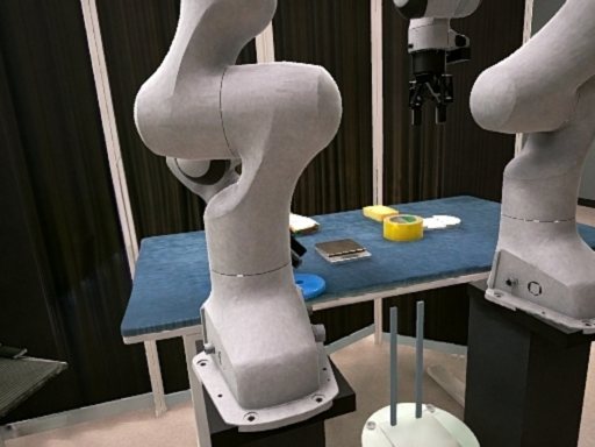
I'd like the distance from the camera to the digital scale seen at (343,248). (in m)
Looking through the camera, the digital scale seen at (343,248) is about 1.012 m away.

I'd like the distance from the camera to the yellow tape roll seen at (407,225). (in m)
Looking through the camera, the yellow tape roll seen at (407,225) is about 1.084 m away.

I'd like the distance from the camera to the spot at (294,130). (in m)
Looking through the camera, the spot at (294,130) is about 0.450 m away.

I'd like the distance from the camera to the yellow sponge seen at (375,213). (in m)
Looking through the camera, the yellow sponge seen at (375,213) is about 1.301 m away.

I'd like the distance from the camera to the spot at (29,83). (in m)
Looking through the camera, the spot at (29,83) is about 1.199 m away.

I'd like the distance from the camera to the spot at (391,98). (in m)
Looking through the camera, the spot at (391,98) is about 1.649 m away.

what is distance of the spot at (332,45) to the camera
(in m)
The spot at (332,45) lies at roughly 1.535 m from the camera.

How distant is the yellow sponge seen at (375,213) from the yellow tape roll seen at (407,225) (m)?
The Euclidean distance from the yellow tape roll seen at (407,225) to the yellow sponge seen at (375,213) measures 0.224 m.

